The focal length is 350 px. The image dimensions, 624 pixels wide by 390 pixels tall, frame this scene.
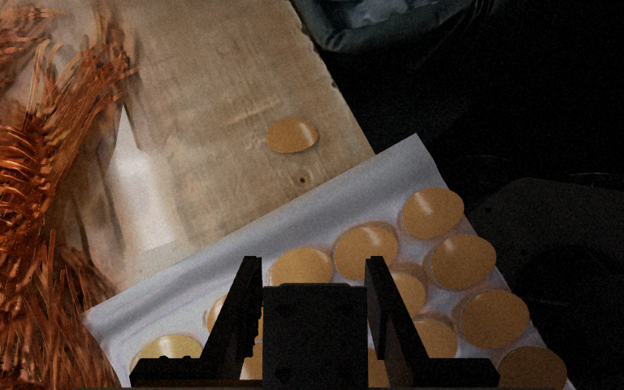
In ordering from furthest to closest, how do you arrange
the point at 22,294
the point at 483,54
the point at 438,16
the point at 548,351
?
the point at 483,54
the point at 438,16
the point at 22,294
the point at 548,351

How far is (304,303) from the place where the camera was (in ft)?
0.295

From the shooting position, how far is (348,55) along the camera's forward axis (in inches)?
14.46

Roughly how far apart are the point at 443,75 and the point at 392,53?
112mm

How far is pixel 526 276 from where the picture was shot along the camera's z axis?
0.714m

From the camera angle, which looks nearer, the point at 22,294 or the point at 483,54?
the point at 22,294

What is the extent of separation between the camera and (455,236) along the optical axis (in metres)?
0.260

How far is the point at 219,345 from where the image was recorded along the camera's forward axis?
0.127m

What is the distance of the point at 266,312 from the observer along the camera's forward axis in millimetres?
90

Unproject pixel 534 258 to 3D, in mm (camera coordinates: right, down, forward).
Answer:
(456, 131, 711)

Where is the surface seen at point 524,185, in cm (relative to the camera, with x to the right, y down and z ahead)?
(46.4, -2.0, 75.7)

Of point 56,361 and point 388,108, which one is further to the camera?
point 388,108

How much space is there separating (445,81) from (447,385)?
460 millimetres

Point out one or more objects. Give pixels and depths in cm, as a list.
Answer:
- white sheet [140,307]: 24.9 cm
- brown lens [491,320]: 24.4 cm

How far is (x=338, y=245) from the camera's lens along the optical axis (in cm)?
26.0

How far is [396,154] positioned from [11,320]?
12.65 inches

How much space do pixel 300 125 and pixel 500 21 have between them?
26.6cm

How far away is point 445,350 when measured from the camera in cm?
24.1
